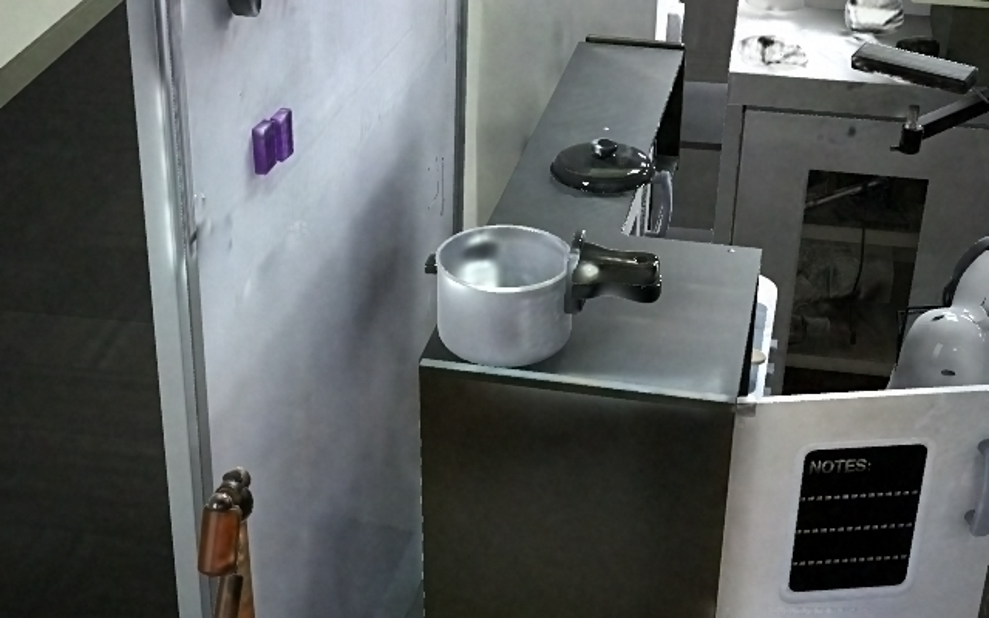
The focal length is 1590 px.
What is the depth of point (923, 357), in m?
1.768
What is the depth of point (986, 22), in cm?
247.7
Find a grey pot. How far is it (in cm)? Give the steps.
Location: (509, 277)
Edges: (437, 296), (657, 296)
Size in the image = 657 − 437 = 220 px
Actual size ≈ 19.8 cm
Depth = focal length × actual size / size in the image = 1590 × 19.8 / 220 = 143.1 cm
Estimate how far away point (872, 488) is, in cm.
148.1
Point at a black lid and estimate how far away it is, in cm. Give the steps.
Location: (583, 173)
Edges: (550, 166), (653, 166)
Size in the image = 653 − 550 = 103 px
Actual size ≈ 11.7 cm
Depth = focal length × actual size / size in the image = 1590 × 11.7 / 103 = 180.6 cm
